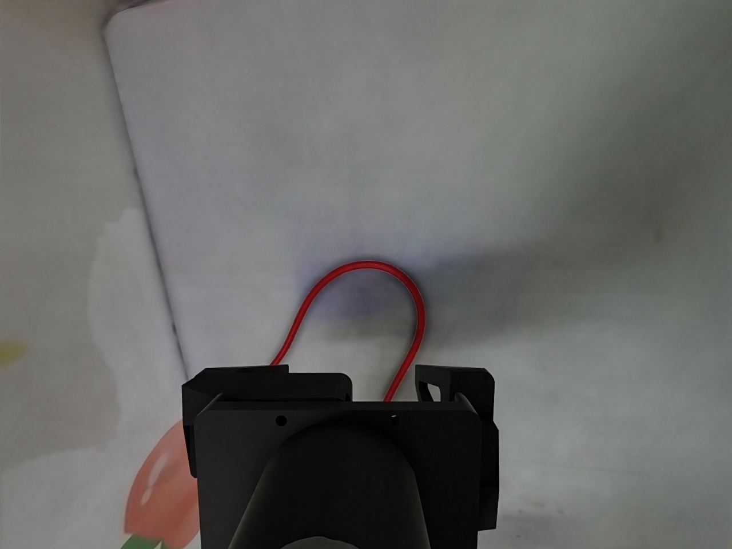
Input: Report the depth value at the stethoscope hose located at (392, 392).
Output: 31.9cm
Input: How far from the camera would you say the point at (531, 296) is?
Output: 27.6cm
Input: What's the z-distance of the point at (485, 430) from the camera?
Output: 12.8cm
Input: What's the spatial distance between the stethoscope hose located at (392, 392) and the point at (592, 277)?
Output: 22.2cm
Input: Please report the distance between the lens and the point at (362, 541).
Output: 6.3cm
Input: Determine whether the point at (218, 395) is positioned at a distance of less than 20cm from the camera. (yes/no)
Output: yes
